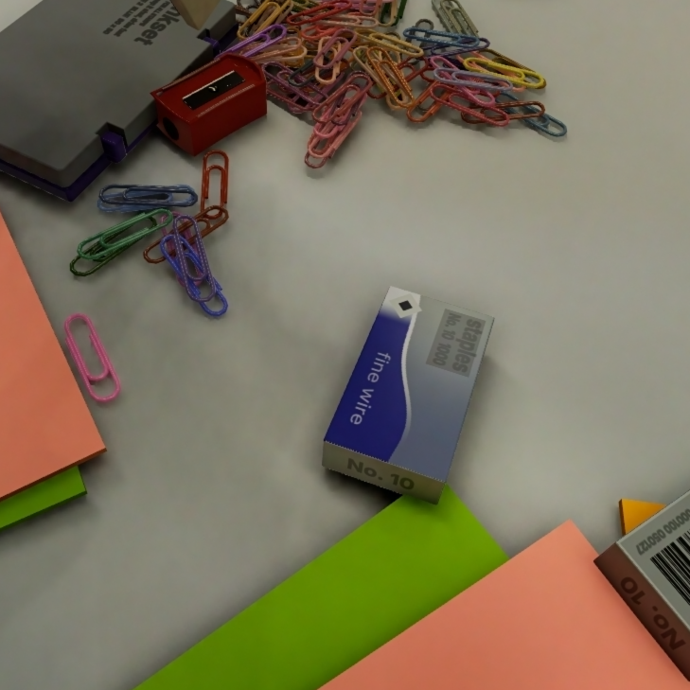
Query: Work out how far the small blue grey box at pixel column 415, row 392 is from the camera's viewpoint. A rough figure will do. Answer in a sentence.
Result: In this image, the depth of the small blue grey box at pixel column 415, row 392 is roughly 17 cm.
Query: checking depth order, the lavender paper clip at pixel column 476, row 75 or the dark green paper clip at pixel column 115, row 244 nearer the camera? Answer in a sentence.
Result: Between the dark green paper clip at pixel column 115, row 244 and the lavender paper clip at pixel column 476, row 75, the nearer to the camera turns out to be the dark green paper clip.
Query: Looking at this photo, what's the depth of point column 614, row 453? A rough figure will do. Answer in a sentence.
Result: Seen from the camera, point column 614, row 453 lies at a depth of 18 cm.
